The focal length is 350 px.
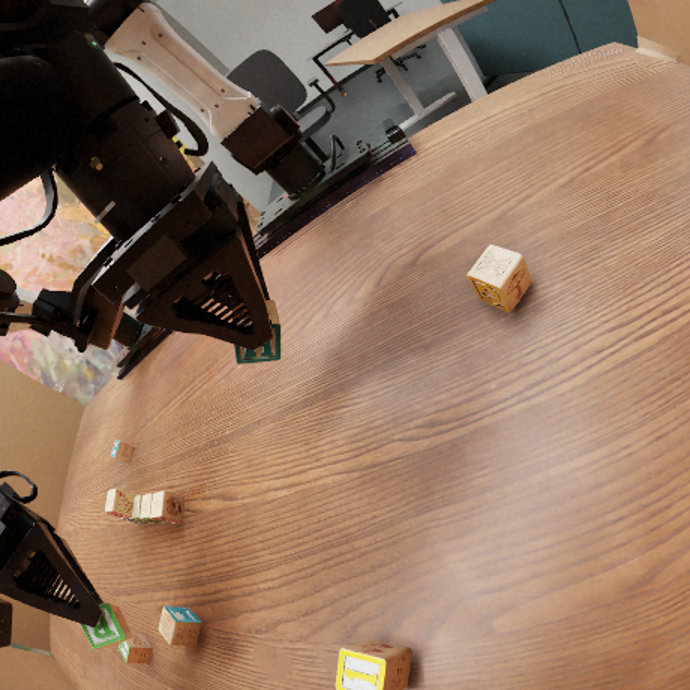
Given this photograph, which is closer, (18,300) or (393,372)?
(393,372)

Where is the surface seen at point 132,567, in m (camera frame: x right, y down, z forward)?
(-0.293, 0.304, 0.350)

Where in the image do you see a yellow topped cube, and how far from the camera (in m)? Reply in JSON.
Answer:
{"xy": [360, 680], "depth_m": 0.126}

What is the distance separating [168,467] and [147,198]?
37.8cm

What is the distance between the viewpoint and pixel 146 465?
1.460 feet

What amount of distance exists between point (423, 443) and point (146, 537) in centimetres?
39.3

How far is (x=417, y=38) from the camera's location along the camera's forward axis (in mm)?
963

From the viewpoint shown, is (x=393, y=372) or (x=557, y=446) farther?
(x=393, y=372)

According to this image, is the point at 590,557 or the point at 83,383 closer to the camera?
the point at 590,557

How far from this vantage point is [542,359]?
0.192 m

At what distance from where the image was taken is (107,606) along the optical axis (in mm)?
155

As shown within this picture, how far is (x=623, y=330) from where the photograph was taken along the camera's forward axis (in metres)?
0.164

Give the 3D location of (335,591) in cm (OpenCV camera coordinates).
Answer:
(-0.7, 16.5, 19.4)

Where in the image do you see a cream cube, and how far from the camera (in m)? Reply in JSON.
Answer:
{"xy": [120, 507], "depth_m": 0.337}

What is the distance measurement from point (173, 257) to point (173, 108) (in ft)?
0.288

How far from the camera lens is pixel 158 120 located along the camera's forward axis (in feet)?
0.416

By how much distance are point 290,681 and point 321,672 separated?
1.32 inches

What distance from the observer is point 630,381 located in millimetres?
149

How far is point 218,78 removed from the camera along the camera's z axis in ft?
0.956
